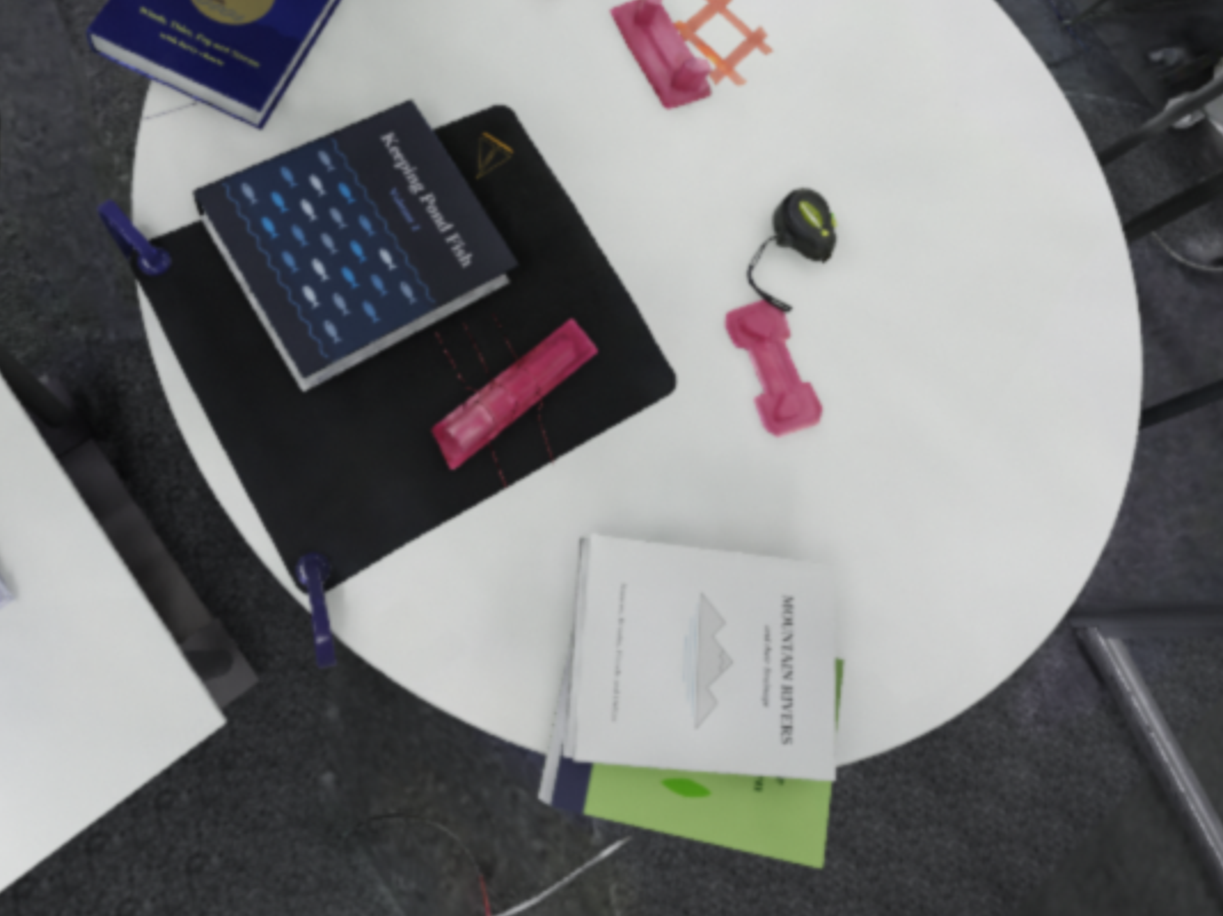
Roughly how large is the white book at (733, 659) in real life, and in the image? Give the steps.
Actual span ~ 23.7 cm
Edge pixels: (570, 646), (833, 667)
Span in the image = sqrt((833 - 570)**2 + (667 - 646)**2) = 264 px
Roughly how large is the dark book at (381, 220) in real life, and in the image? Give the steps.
Actual span ~ 24.0 cm
Edge pixels: (245, 293), (462, 178)
Span in the image = sqrt((462 - 245)**2 + (293 - 178)**2) = 246 px
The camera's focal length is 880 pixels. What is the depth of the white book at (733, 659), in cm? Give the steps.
Depth = focal length * actual span / span in the image = 880 * 23.7 / 264 = 79.0 cm
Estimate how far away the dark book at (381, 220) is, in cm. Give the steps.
Depth = focal length * actual span / span in the image = 880 * 24.0 / 246 = 85.9 cm
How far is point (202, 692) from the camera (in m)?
0.712
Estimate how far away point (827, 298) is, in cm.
100.4
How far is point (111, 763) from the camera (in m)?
0.682
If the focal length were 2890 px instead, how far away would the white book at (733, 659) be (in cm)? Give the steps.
Depth = focal length * actual span / span in the image = 2890 * 23.7 / 264 = 259.4 cm
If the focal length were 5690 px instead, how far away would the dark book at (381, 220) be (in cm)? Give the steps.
Depth = focal length * actual span / span in the image = 5690 * 24.0 / 246 = 555.1 cm
